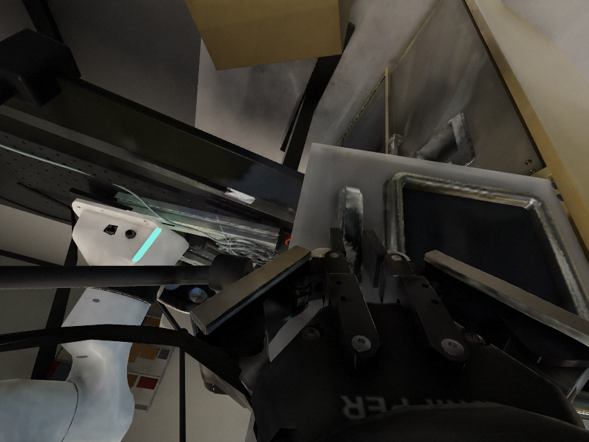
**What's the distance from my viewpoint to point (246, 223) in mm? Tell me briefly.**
Around 496 millimetres.

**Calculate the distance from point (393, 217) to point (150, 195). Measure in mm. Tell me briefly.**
Looks like 474 millimetres.

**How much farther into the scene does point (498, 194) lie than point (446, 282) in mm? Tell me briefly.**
It's 113 millimetres farther away.

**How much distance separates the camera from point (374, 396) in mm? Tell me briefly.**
Somewhere near 60 millimetres.

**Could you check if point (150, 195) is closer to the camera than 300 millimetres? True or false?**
false

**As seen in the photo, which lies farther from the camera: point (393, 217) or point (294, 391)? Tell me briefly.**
Point (393, 217).

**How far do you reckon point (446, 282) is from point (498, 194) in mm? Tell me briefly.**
About 175 millimetres, straight-line.

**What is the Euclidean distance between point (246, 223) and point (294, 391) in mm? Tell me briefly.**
~447 millimetres

